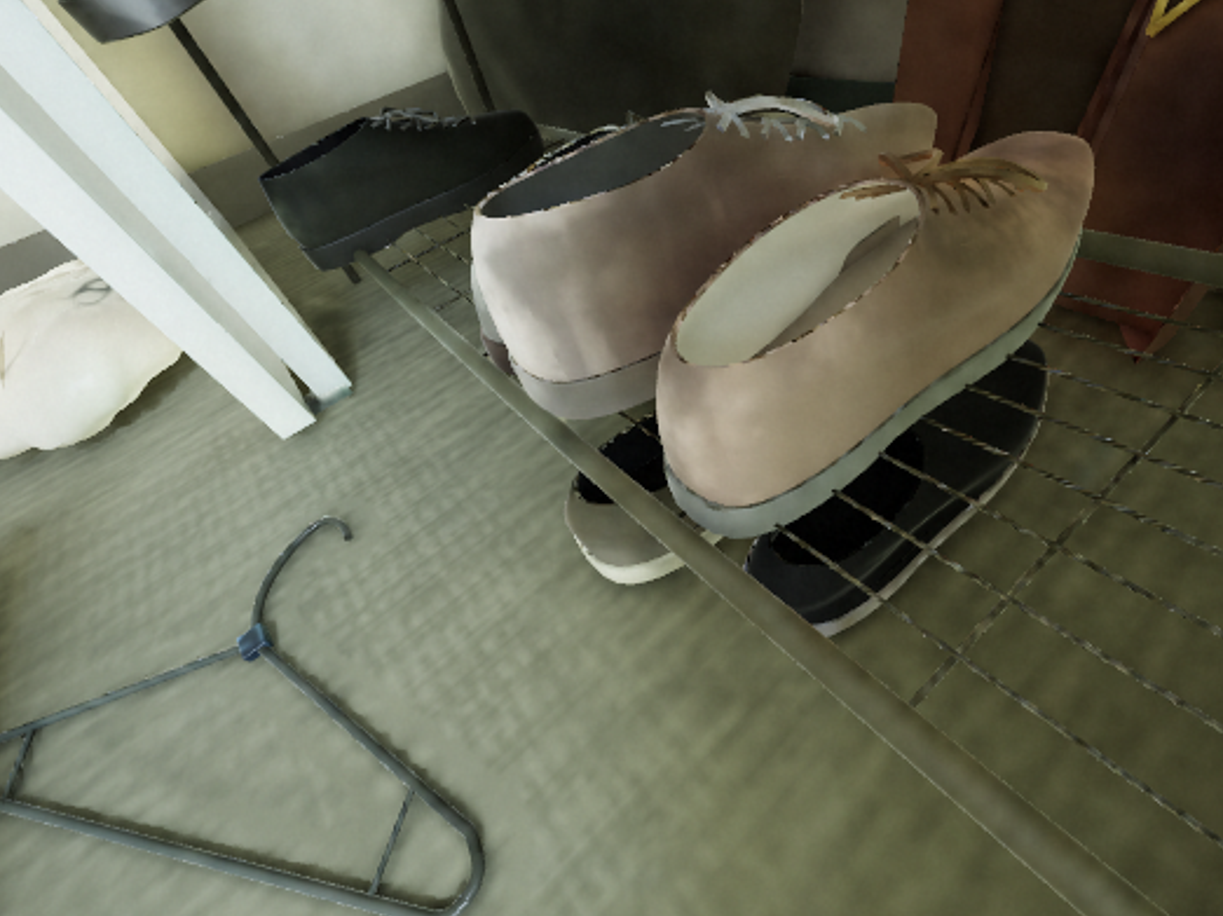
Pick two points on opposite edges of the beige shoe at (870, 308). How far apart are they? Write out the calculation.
True size ~ 10.1 cm
Edge pixels: (791, 208), (944, 401)
Size in the image = sqrt((944 - 791)**2 + (401 - 208)**2) = 246 px
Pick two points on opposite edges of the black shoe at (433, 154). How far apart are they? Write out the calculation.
True size ~ 26.1 cm
Edge pixels: (283, 224), (525, 112)
Size in the image = sqrt((525 - 283)**2 + (224 - 112)**2) = 267 px
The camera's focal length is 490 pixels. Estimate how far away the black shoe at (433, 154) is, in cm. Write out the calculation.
Distance from the camera = focal length * true size / size in the image = 490 * 26.1 / 267 = 47.9 cm
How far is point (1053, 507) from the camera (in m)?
0.304
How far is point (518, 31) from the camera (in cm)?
64.7
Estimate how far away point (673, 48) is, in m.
0.513
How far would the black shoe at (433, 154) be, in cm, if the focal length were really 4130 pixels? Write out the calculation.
Distance from the camera = focal length * true size / size in the image = 4130 * 26.1 / 267 = 403.7 cm
